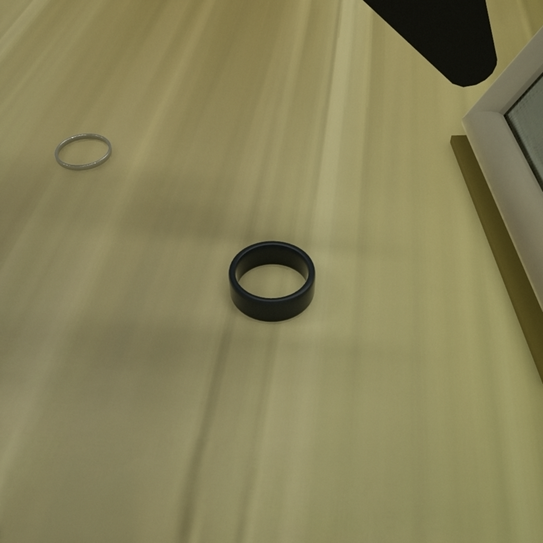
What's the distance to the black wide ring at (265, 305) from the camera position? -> ~17.5 centimetres.
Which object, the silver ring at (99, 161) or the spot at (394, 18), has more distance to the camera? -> The silver ring at (99, 161).
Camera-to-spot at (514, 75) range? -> ~20.5 centimetres.
